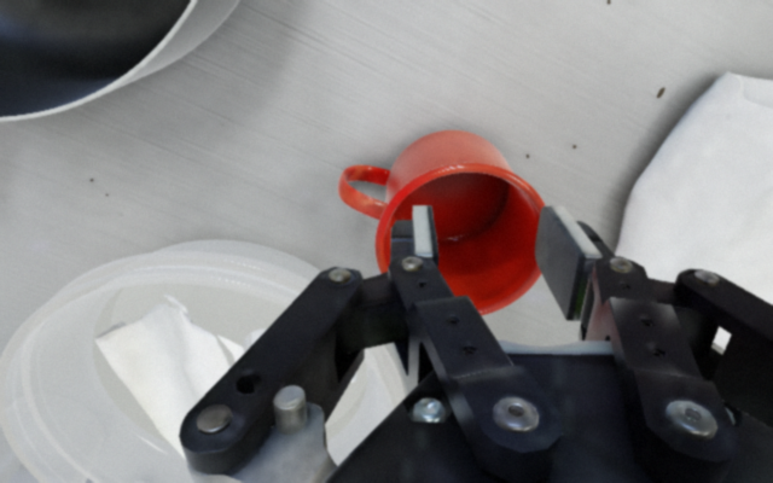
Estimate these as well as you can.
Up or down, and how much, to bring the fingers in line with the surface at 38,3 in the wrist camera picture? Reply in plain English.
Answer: The up/down move of the end effector in its own frame that lines it up with the surface at 38,3 is 6.5 cm up.
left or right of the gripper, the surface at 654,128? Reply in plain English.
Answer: To bring the tool in line with the surface at 654,128, nudge it right.
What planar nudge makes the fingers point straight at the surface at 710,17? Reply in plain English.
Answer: Lining the jaws up with the surface at 710,17 requires a translation of 14.4 cm right and 5.8 cm up.
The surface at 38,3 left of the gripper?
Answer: yes
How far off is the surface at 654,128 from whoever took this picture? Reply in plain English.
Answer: Seen from the camera, the surface at 654,128 lies at a depth of 30.0 cm.
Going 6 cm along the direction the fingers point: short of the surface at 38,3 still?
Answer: yes
